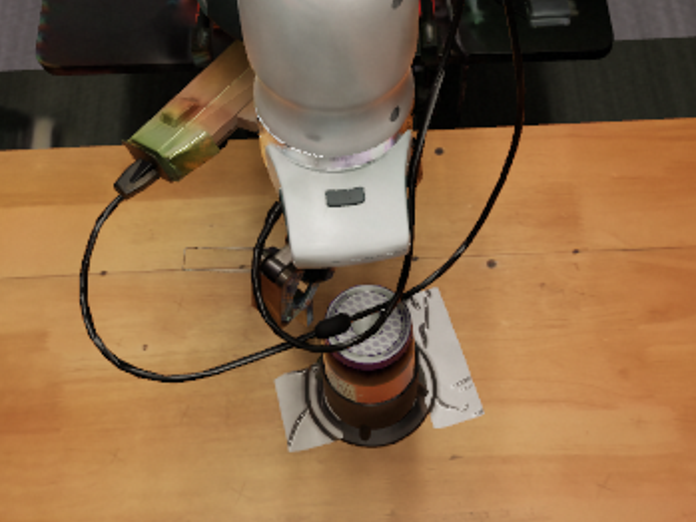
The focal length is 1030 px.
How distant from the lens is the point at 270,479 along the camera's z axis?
2.796 feet

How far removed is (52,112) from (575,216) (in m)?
1.446

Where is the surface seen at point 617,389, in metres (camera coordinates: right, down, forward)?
(0.229, 0.110, 0.878)

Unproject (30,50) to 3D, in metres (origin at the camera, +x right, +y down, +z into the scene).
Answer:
(-0.679, -0.451, 2.201)

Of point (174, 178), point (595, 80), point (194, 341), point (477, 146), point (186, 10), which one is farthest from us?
point (595, 80)

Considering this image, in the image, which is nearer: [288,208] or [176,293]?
[288,208]

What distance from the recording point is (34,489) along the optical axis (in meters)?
0.856

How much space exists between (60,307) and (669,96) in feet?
4.959

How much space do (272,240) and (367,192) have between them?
42.0 cm

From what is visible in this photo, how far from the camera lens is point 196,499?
84.7 centimetres

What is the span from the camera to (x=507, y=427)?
0.866m

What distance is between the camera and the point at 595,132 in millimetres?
1004

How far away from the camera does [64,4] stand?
1.132 meters

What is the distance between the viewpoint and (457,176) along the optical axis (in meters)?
0.986

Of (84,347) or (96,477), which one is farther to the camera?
(84,347)

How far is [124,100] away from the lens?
2.128 metres

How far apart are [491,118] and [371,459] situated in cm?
132.4

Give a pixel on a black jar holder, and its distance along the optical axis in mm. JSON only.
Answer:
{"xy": [312, 421], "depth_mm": 874}
